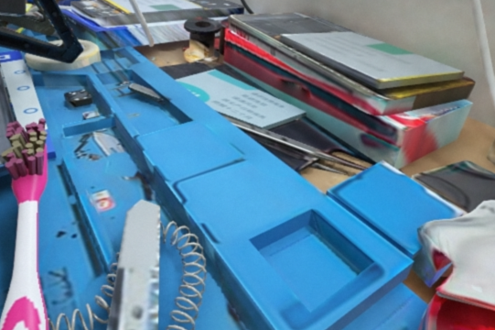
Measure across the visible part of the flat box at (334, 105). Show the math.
Actual size ≈ 13.6 cm
Edges: (250, 80), (453, 141)
Size in the image = √((453 - 250)² + (141 - 80)²) = 212 px
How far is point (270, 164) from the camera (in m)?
0.173
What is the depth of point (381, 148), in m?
0.187
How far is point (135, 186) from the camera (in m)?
0.170
